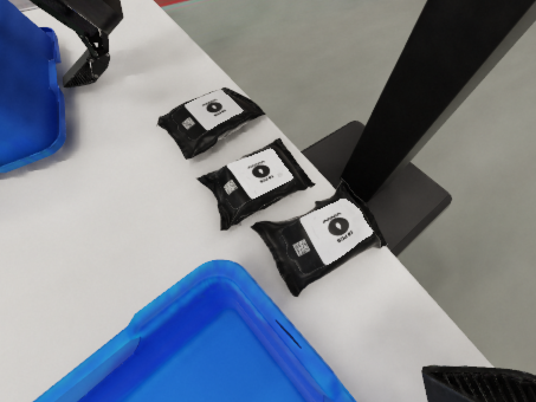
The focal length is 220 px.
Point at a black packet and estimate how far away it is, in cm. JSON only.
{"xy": [301, 258], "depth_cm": 22.7}
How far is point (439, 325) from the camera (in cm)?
22.8
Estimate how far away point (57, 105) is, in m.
0.320
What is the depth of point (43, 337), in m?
0.207
